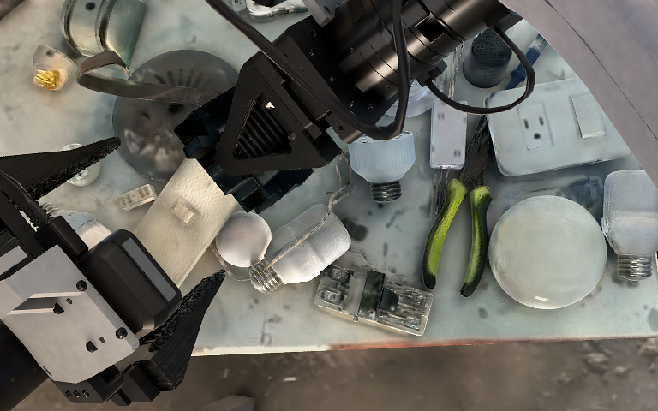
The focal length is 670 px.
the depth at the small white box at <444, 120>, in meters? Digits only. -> 0.578
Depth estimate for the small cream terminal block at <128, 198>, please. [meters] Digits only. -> 0.584
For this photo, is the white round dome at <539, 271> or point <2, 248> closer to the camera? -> point <2, 248>
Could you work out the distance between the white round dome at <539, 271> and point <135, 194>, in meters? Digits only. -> 0.343
